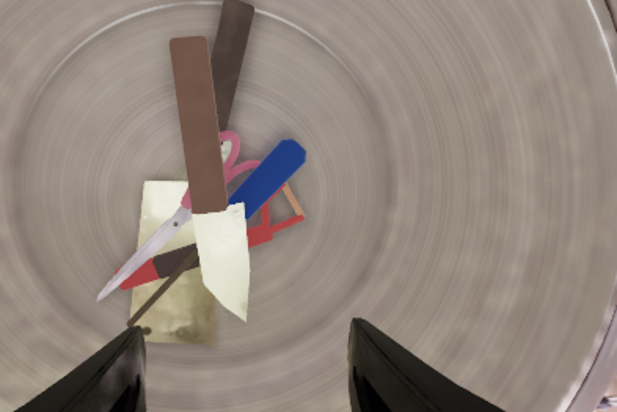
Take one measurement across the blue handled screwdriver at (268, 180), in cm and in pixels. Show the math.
Real span: about 2.5 cm
Opposite edges: (256, 168), (277, 189)
Span in pixels = sqrt((277 - 256)^2 + (189 - 168)^2) = 30 px
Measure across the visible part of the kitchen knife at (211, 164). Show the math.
Real span: about 21.5 cm
Opposite edges: (194, 36), (231, 311)
Span in pixels = sqrt((231 - 194)^2 + (311 - 36)^2) = 277 px
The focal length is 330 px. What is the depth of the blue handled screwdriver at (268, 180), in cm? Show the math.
Distance from the camera = focal length * real span / span in pixels = 330 * 2.5 / 30 = 27.5 cm
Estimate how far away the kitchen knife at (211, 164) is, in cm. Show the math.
Distance from the camera = focal length * real span / span in pixels = 330 * 21.5 / 277 = 25.6 cm
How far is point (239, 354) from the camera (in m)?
0.35
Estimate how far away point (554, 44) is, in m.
0.14
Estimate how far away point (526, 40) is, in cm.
15.4
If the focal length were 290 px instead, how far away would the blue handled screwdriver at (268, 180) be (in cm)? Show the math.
Distance from the camera = focal length * real span / span in pixels = 290 * 2.5 / 30 = 24.2 cm
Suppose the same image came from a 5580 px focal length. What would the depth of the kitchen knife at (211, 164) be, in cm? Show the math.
Distance from the camera = focal length * real span / span in pixels = 5580 * 21.5 / 277 = 433.1 cm
